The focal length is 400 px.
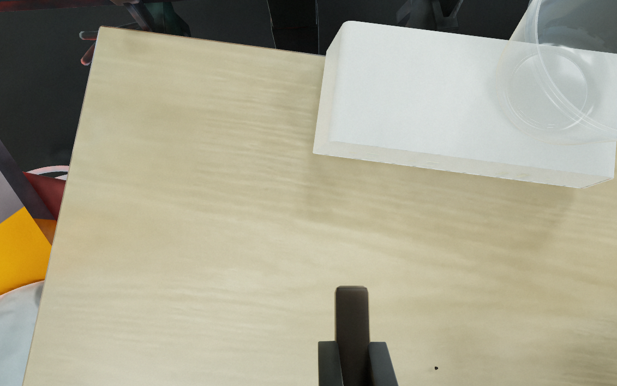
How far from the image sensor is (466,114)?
0.235 meters

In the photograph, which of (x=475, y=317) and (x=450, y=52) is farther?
(x=475, y=317)

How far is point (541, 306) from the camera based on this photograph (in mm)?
273

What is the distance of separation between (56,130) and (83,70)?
177 millimetres

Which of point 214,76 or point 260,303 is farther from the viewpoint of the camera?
point 214,76

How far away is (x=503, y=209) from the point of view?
11.10 inches

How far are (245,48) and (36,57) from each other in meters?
1.085

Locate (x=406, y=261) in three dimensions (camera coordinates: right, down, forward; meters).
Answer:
(0.069, 0.048, 0.280)

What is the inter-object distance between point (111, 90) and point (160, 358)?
195 millimetres

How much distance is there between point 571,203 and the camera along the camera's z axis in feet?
0.922

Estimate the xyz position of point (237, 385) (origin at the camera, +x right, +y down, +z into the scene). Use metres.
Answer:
(-0.048, 0.130, 0.274)

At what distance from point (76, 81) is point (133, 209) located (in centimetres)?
99.2

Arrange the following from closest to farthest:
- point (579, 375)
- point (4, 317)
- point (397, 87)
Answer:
point (397, 87) < point (579, 375) < point (4, 317)

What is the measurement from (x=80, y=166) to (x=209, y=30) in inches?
35.97

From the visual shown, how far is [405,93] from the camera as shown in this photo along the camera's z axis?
23.7 cm

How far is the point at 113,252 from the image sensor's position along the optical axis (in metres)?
0.287

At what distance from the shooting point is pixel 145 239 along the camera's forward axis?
28.7cm

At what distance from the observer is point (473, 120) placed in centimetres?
23.4

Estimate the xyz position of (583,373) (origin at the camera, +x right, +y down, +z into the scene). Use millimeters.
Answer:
(187, 122, 267)

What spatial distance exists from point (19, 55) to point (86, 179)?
1.082 meters

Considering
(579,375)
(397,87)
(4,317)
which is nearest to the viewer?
(397,87)

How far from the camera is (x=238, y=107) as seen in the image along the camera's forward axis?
29.7cm

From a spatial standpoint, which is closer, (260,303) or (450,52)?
(450,52)
